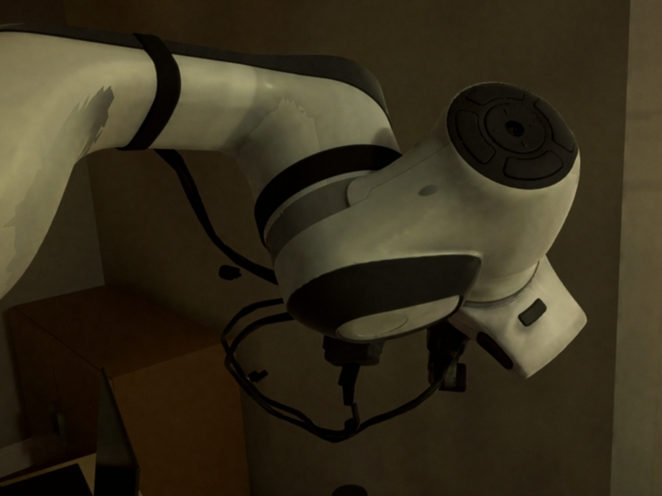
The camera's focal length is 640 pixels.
Input: From the camera, how far is the laptop near (119, 478) (inches)?
Output: about 33.0 inches
Input: In this picture, how far from the camera is point (13, 98) (inches)?
Output: about 9.4 inches
Input: How far back from the lens is point (216, 469) (inches)?
Output: about 87.1 inches
